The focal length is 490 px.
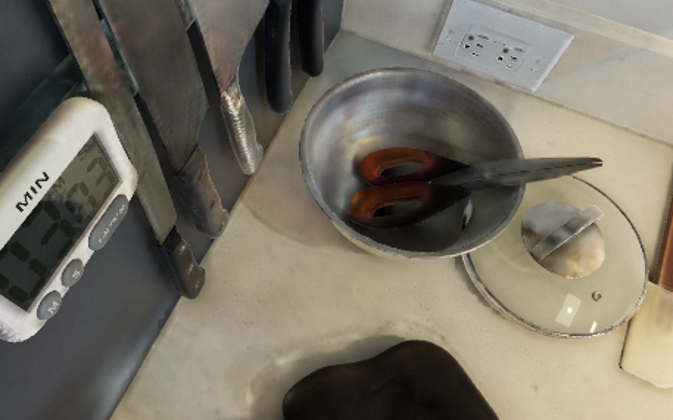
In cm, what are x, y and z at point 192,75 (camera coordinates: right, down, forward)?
(-7.7, -7.2, 25.6)

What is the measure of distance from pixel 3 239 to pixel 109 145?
0.053 m

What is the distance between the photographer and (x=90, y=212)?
18.7cm

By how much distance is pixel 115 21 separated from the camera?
0.180 m

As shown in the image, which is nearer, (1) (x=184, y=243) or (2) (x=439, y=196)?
(1) (x=184, y=243)

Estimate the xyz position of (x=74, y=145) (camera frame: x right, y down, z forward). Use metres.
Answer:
(-0.091, -0.023, 0.163)

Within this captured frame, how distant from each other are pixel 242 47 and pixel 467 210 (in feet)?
0.906

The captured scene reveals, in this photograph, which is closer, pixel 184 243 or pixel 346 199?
pixel 184 243

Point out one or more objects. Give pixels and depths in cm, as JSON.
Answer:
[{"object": "utensil", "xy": [430, 193], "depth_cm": 44.6}, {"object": "spatula", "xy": [642, 350], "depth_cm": 44.1}, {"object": "kitchen timer", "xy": [58, 207], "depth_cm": 16.7}]

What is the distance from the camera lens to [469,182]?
442 mm

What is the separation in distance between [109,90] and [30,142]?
0.161 feet

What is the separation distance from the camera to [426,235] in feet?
1.564

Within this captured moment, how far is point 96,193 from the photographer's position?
187 millimetres

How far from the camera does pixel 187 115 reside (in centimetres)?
26.9

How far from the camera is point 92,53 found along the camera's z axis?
177mm

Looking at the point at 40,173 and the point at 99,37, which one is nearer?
the point at 40,173

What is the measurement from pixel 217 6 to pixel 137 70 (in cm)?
6.8

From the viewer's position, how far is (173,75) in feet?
0.776
